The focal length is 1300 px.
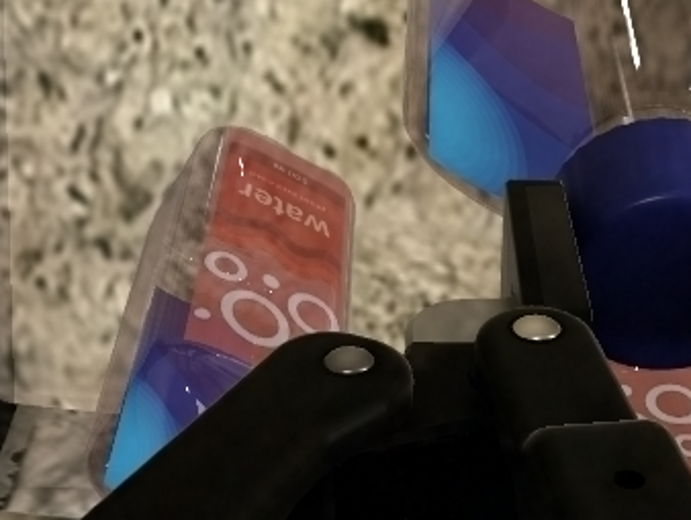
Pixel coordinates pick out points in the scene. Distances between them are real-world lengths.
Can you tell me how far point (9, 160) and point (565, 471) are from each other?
382mm

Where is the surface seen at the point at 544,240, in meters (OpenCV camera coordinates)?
(0.023, -0.002, 0.150)

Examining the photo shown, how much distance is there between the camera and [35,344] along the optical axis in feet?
1.646

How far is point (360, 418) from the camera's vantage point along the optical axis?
4.55 inches

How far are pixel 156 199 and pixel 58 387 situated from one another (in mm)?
99

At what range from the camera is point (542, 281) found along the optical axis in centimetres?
14.1

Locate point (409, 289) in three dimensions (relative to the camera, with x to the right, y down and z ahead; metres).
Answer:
(0.024, 0.011, 0.480)

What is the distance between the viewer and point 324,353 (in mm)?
123

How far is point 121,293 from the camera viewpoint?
0.486 metres

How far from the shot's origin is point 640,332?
170 millimetres

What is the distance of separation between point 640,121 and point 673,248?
19mm

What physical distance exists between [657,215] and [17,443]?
0.387 meters

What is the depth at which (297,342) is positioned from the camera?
12.5cm

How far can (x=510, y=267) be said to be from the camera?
15.5 centimetres

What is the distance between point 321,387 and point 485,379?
0.62 inches

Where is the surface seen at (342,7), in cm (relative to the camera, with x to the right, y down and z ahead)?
(-0.1, -8.1, 41.6)

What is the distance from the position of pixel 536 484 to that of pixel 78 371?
42.4cm

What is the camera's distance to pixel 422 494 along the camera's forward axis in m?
0.123
